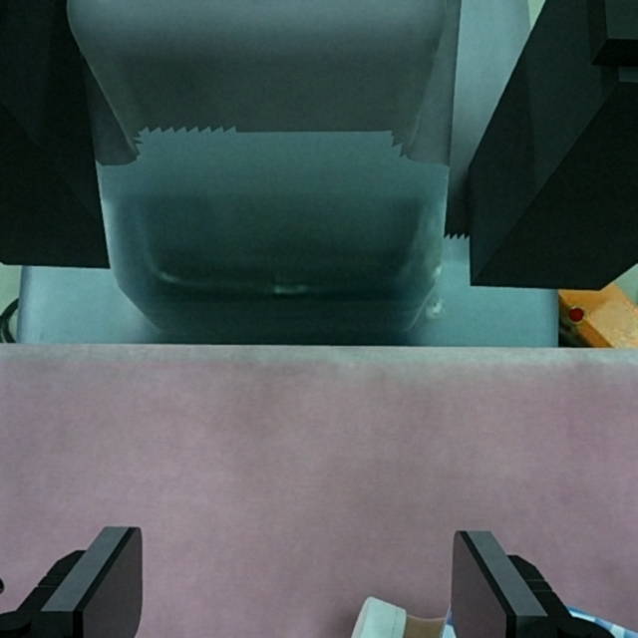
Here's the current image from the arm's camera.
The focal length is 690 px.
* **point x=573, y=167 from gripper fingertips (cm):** 41.2
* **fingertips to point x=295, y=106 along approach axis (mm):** 297
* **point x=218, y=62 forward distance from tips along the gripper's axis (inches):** 10.0
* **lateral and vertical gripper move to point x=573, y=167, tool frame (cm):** right 18.7, up 12.6
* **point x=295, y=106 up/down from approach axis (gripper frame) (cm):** up 15.7
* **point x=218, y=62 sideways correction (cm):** left 4.6
